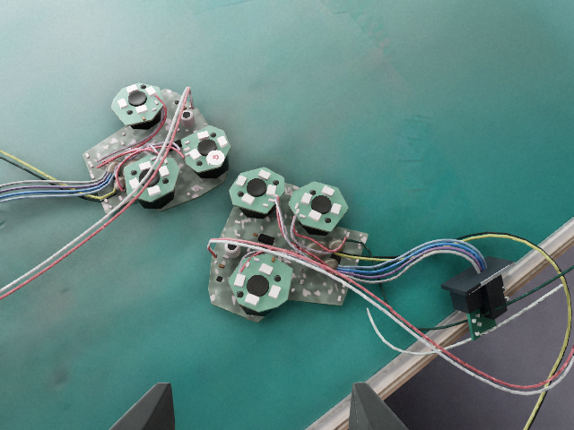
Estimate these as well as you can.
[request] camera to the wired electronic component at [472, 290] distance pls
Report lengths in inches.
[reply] 6.1 inches from the camera.
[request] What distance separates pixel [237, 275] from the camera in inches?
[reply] Roughly 6.4 inches from the viewpoint.
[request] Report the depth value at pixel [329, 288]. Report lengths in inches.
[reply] That's 6.8 inches.
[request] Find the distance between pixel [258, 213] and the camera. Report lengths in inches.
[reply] 7.2 inches.
